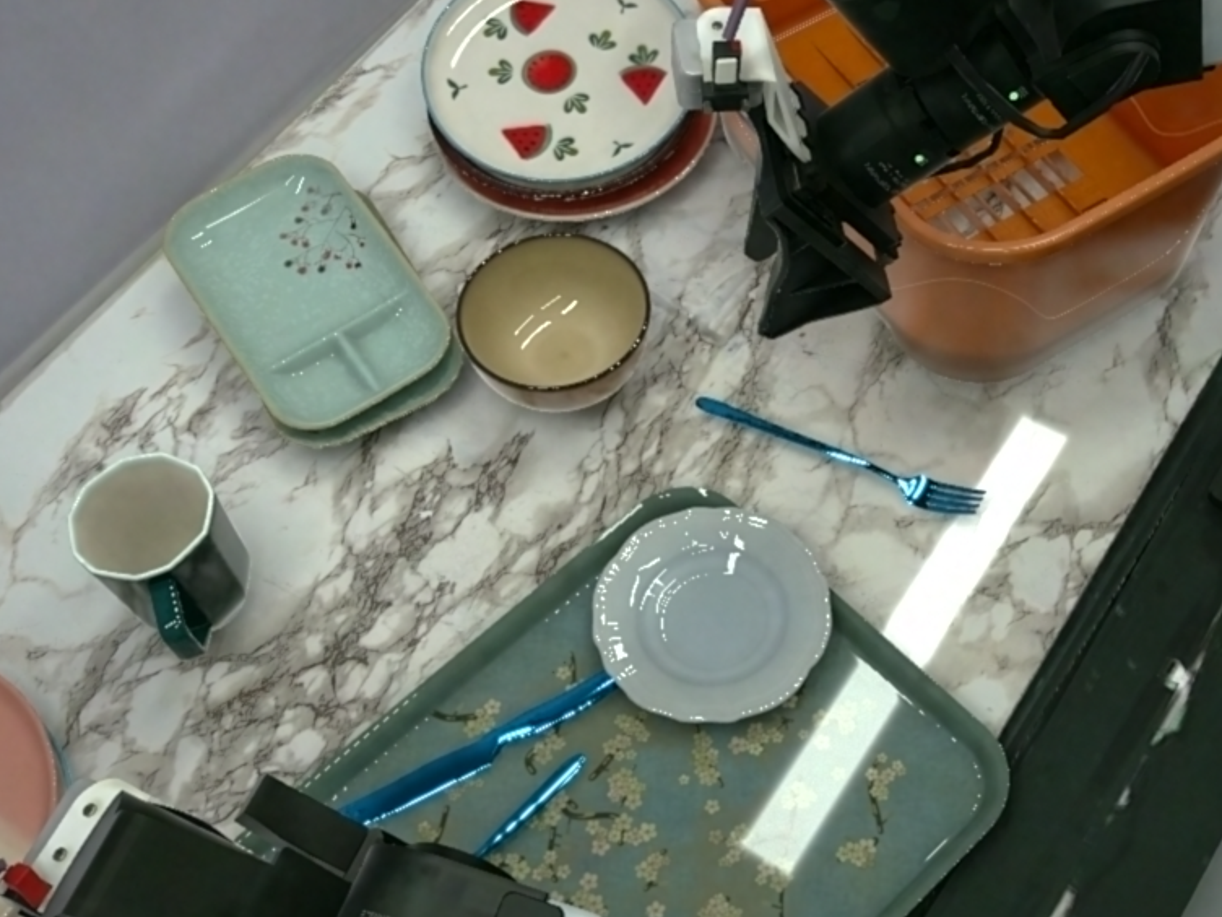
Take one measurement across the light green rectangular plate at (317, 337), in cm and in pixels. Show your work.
Real size ~ 13.5 cm
Edges: (224, 343), (386, 233)
Size in pixels = sqrt((386 - 224)**2 + (343 - 233)**2) = 196 px
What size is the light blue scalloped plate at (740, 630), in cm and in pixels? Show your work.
Real size ~ 14.8 cm
Edges: (593, 615), (829, 615)
Size in pixels = 829 - 593 = 236 px
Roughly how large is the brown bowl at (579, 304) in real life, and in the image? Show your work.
Real size ~ 13.1 cm
Edges: (455, 321), (651, 321)
Size in pixels = 651 - 455 = 196 px
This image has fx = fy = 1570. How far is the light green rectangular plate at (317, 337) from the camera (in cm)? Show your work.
Depth = focal length * real size / size in pixels = 1570 * 13.5 / 196 = 108.1 cm
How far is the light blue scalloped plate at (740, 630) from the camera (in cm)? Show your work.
Depth = focal length * real size / size in pixels = 1570 * 14.8 / 236 = 98.5 cm
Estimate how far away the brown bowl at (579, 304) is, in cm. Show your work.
Depth = focal length * real size / size in pixels = 1570 * 13.1 / 196 = 104.9 cm
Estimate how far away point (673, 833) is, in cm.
93.1
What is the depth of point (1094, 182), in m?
1.153
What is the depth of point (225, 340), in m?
1.065
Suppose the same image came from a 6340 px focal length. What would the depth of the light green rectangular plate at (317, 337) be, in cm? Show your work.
Depth = focal length * real size / size in pixels = 6340 * 13.5 / 196 = 436.7 cm
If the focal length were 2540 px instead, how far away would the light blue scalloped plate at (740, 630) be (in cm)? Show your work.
Depth = focal length * real size / size in pixels = 2540 * 14.8 / 236 = 159.3 cm
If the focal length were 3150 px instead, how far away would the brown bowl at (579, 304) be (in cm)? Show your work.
Depth = focal length * real size / size in pixels = 3150 * 13.1 / 196 = 210.5 cm
